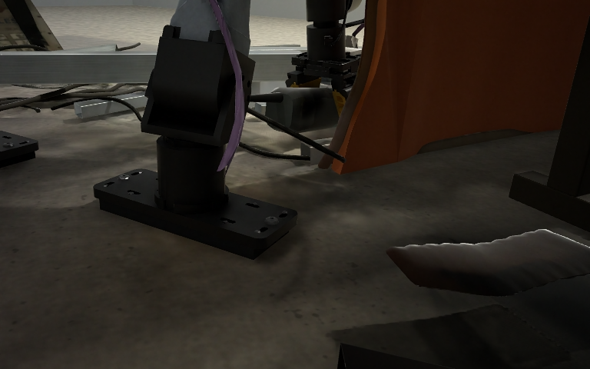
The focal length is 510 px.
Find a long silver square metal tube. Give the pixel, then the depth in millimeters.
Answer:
(60, 63), 840 millimeters

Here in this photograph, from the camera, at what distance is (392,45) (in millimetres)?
596

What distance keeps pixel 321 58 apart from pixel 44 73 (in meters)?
0.466

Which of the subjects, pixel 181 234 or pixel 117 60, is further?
pixel 117 60

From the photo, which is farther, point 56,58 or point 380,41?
point 56,58

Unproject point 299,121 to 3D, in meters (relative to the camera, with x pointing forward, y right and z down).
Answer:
(0.702, 0.007, -0.087)

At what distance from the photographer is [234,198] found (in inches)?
19.37

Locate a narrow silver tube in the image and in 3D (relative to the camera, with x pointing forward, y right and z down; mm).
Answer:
[102,109], at (812, -308, -120)

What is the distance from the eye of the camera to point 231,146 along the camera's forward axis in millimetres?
355

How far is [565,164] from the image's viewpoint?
53.2 centimetres

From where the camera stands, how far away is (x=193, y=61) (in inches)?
17.09

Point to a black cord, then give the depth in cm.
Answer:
(296,135), 56.6 cm

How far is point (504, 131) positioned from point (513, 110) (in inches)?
1.58

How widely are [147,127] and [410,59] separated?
12.79 inches

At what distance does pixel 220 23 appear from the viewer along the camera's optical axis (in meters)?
0.423

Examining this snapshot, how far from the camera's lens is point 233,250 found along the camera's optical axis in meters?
0.437

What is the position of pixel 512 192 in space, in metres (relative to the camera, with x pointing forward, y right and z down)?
(0.592, 0.254, 0.009)

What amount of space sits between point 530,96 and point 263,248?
592 millimetres

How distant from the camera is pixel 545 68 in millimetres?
794

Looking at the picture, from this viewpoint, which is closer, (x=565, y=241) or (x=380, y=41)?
(x=565, y=241)
